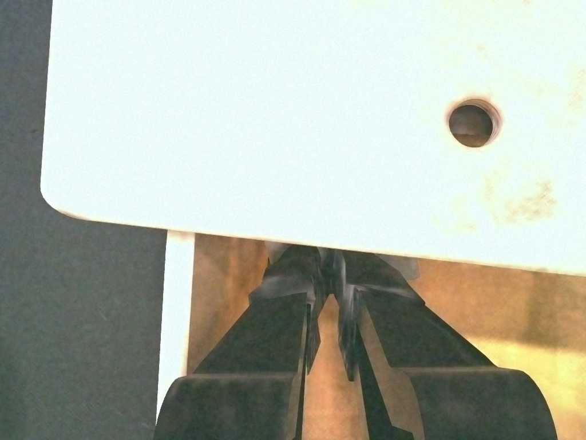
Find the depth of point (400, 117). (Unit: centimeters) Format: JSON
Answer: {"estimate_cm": 10.9}
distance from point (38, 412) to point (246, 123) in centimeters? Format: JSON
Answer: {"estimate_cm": 17.5}
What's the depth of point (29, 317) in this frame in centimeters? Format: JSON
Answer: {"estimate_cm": 23.9}
